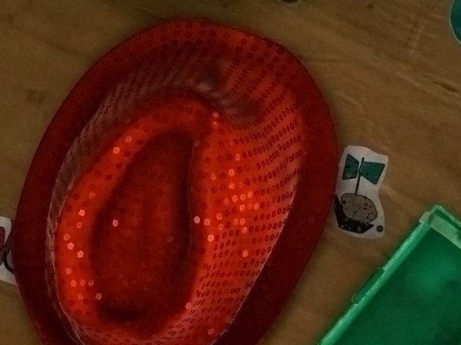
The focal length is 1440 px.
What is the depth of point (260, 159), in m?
0.918
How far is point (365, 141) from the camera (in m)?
0.983
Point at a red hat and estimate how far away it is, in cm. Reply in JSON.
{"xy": [141, 291], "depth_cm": 92.2}
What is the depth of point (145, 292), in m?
0.921
